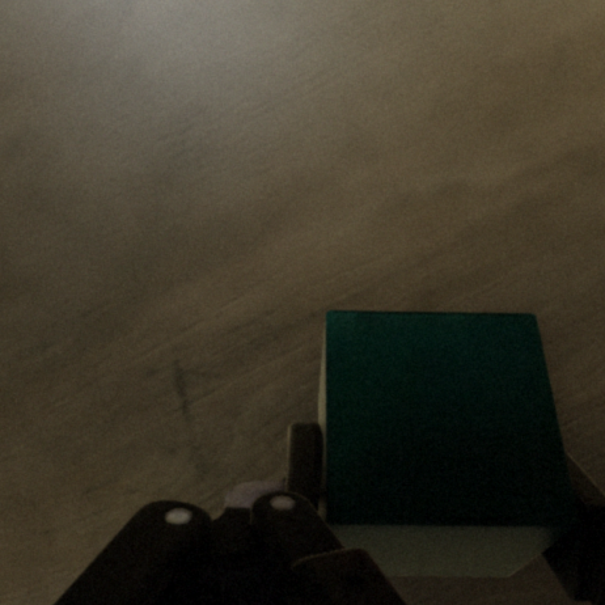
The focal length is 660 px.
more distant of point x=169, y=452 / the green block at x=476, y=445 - point x=169, y=452
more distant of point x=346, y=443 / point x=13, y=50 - point x=13, y=50
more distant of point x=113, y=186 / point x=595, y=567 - point x=113, y=186
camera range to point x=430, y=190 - 0.200 meters
